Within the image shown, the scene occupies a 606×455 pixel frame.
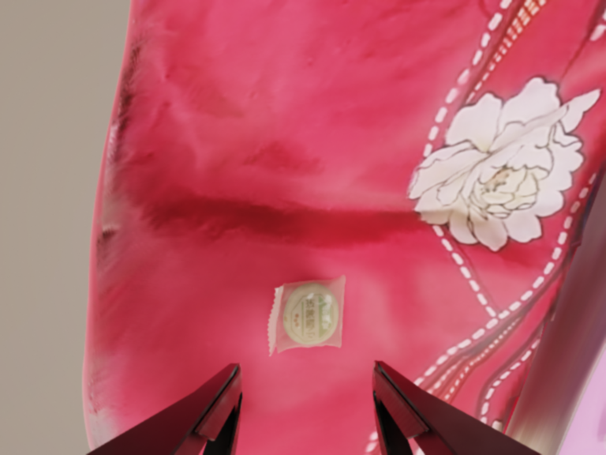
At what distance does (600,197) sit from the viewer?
0.639ft

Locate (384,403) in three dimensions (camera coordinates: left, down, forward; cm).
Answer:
(-2.8, 6.0, 11.9)

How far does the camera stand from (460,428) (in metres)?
0.09

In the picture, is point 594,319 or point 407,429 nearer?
point 407,429

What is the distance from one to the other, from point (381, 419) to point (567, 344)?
13.8 centimetres

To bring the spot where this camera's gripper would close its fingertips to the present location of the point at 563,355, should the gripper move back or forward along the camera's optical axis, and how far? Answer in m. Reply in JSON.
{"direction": "forward", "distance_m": 0.055}

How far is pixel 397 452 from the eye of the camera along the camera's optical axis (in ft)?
0.40

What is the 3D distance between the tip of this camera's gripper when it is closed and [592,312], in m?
0.16

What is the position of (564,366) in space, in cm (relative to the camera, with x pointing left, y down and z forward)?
(-14.8, 7.9, 19.8)

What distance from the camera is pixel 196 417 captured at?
0.304 ft

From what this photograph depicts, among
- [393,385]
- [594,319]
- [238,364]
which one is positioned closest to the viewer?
[393,385]

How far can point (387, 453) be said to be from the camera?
0.12 meters

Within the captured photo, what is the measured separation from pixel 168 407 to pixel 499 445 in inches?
3.33

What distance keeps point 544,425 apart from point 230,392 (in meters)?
0.20

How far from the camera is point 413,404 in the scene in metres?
0.10

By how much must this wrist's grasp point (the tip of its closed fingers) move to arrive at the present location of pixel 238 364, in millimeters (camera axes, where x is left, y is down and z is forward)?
(28, -8, -4)

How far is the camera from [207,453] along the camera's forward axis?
120 mm

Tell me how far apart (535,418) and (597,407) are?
0.143ft

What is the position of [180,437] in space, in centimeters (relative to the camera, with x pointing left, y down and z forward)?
(2.9, 4.9, 8.2)

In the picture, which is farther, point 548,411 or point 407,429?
point 548,411

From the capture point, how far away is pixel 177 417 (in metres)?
0.09

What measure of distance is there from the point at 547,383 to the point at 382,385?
15.3 centimetres

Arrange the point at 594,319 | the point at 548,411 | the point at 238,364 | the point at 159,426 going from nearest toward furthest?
the point at 159,426
the point at 238,364
the point at 594,319
the point at 548,411

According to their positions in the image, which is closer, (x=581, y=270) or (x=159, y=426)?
(x=159, y=426)

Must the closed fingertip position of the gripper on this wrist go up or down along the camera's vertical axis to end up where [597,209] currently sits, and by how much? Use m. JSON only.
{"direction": "up", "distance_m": 0.073}

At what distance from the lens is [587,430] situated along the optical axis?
0.22 metres

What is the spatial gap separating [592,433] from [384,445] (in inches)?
7.63
